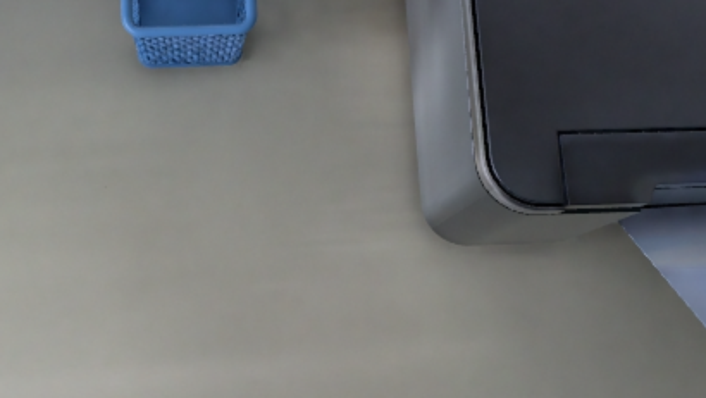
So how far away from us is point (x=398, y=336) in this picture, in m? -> Approx. 0.792 meters
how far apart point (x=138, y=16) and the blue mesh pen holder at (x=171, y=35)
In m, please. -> Approx. 0.099 meters
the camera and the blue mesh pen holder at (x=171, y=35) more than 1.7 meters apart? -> Nope
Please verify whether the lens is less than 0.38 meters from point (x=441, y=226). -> Nope
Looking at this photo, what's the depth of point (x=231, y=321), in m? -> Approx. 0.780 meters
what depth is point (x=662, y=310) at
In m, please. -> Approx. 0.817 meters
